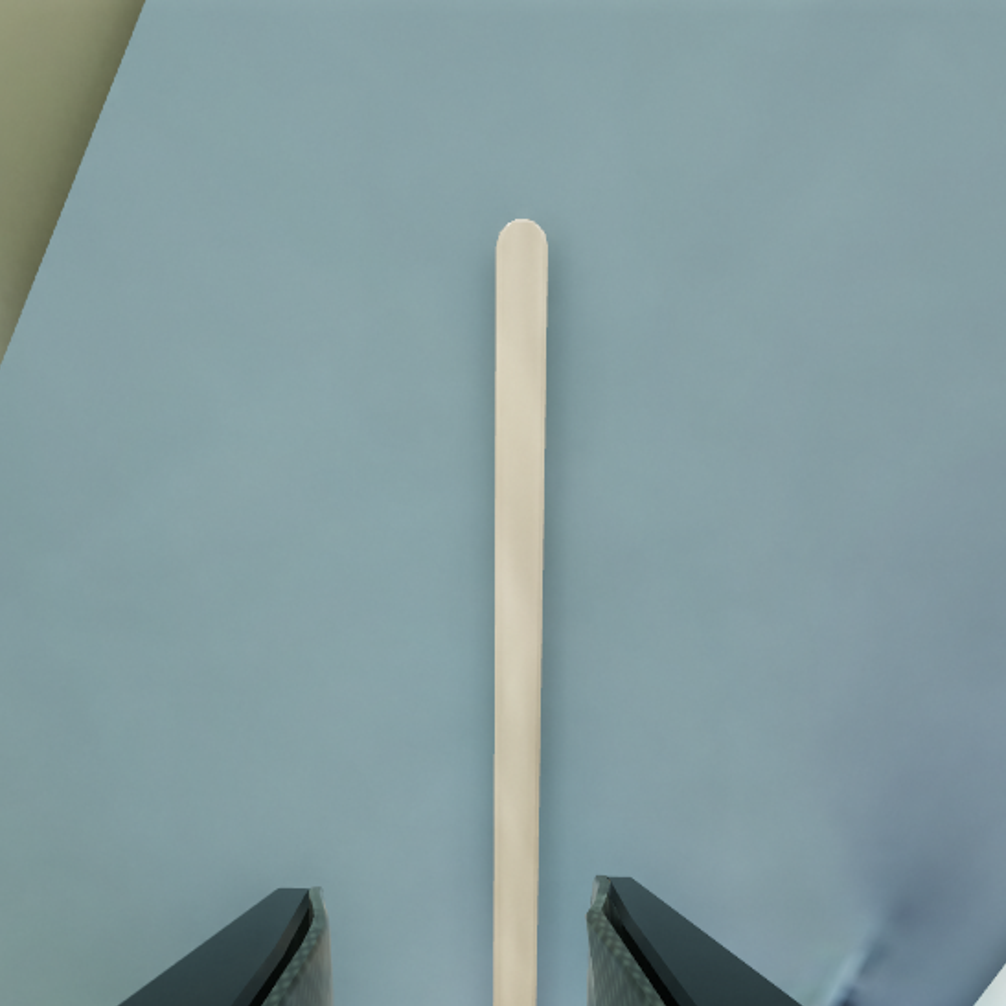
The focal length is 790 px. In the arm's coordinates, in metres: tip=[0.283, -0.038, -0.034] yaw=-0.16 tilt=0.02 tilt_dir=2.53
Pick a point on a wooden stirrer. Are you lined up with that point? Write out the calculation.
Wooden stirrer: pixel (514, 407)
Where the gripper would land: (470, 778)
Error right in the picture ≈ 0.005 m
Error up in the picture ≈ 0.049 m
Picture right, in the arm's axes = (cos(yaw), sin(yaw)) = (cos(-0.16), sin(-0.16)) = (0.987, -0.159)
Picture up, in the arm's axes = (-sin(yaw), cos(yaw)) = (0.159, 0.987)
Move = error right × picture right + error up × picture up = 0.005 × (0.987, -0.159) + 0.049 × (0.159, 0.987) = (0.013, 0.048) m
New position = tip + move = (0.283, -0.038) + (0.013, 0.048) = (0.296, 0.010) m
Length of the move = √(0.013² + 0.048²) = 0.050 m
Lined up (within 0.02 m)? 0.050 ≥ 0.02, so no
